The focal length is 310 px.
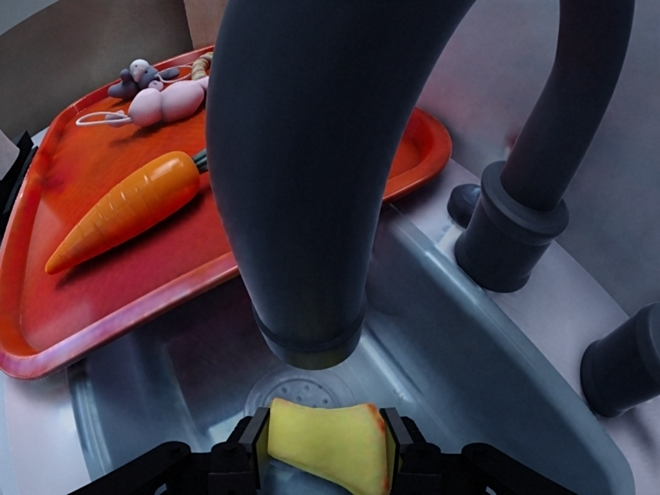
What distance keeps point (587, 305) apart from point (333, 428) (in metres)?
0.136

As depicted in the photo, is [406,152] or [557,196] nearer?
[557,196]

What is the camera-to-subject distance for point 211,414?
0.145 meters

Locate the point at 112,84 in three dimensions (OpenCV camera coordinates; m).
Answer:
(-0.300, -0.226, 0.307)

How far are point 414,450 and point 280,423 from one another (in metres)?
0.058

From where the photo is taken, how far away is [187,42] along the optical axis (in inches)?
15.01

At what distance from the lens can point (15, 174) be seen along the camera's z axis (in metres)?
0.188

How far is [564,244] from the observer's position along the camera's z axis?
0.136 m

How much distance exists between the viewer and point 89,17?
0.840 feet

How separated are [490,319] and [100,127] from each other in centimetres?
36.7

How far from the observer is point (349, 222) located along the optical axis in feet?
0.104

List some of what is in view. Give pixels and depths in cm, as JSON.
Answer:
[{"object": "carrot", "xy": [126, 217], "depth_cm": 12.3}, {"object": "pink plush toy", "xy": [153, 106], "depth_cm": 20.1}, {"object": "gray plush toy", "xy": [145, 73], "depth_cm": 26.9}, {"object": "yellow sponge", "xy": [328, 434], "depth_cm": 11.1}]

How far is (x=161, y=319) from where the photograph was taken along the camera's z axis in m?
0.182

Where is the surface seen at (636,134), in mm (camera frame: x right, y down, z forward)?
(130, -48, 77)

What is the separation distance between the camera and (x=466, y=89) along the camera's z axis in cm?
14.9

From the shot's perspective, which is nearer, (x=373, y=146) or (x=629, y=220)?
(x=373, y=146)

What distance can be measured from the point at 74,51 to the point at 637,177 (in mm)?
609

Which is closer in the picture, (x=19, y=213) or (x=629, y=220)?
(x=629, y=220)
